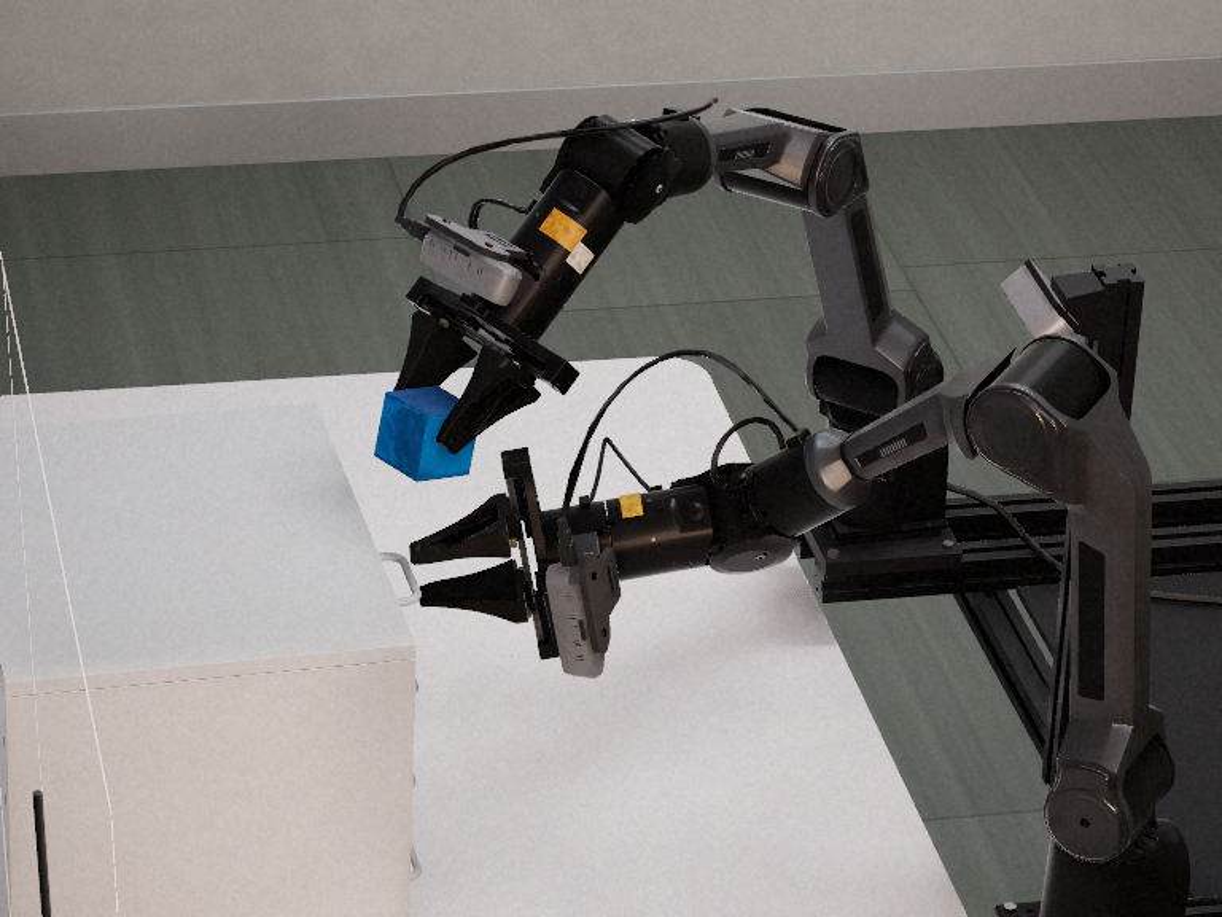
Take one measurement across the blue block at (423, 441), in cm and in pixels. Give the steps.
Real size ~ 6.7 cm
Edge pixels: (417, 388), (429, 480)
Apparent size = sqrt((429 - 417)**2 + (480 - 388)**2) = 93 px
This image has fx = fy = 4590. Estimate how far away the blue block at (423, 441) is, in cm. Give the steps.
Depth = focal length * real size / apparent size = 4590 * 6.7 / 93 = 330.7 cm
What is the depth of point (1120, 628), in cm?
301.8
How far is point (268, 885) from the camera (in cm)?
302.7
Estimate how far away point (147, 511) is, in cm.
310.6
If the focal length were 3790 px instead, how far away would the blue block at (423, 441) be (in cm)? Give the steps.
Depth = focal length * real size / apparent size = 3790 * 6.7 / 93 = 273.0 cm
